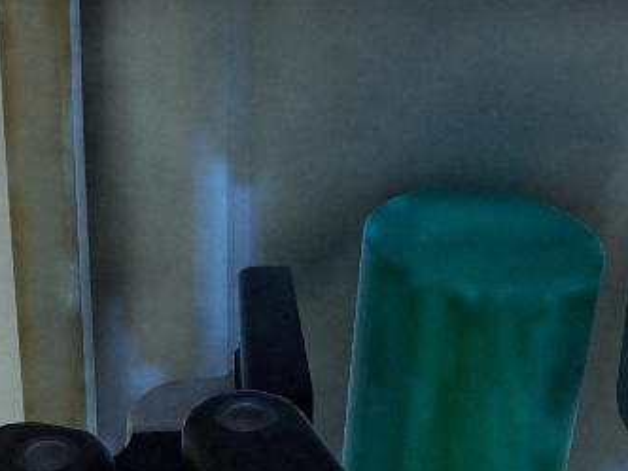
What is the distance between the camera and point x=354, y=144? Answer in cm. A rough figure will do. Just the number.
18
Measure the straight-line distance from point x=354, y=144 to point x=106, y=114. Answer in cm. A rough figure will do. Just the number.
3
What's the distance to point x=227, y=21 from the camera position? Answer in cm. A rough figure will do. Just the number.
17
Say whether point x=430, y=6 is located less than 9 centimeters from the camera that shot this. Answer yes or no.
no
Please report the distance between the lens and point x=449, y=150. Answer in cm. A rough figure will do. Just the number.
18
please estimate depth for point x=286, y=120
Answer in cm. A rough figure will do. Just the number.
18
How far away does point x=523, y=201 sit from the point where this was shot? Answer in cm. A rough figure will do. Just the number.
18
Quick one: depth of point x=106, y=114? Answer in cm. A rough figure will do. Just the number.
17
